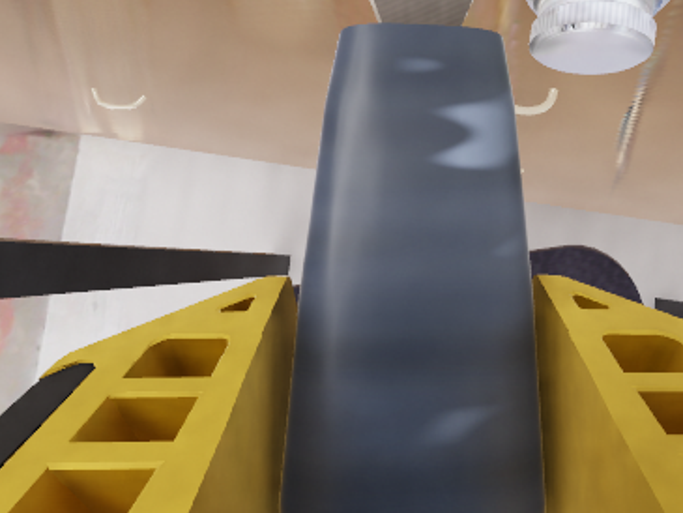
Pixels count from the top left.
How far back from the lens is the metal file seen at (x=401, y=120)?
=> 7.9 centimetres
depth from camera for the spot at pixel (x=261, y=457)
=> 7.3 centimetres
i need the depth for the spot at pixel (x=322, y=285)
=> 7.9 centimetres
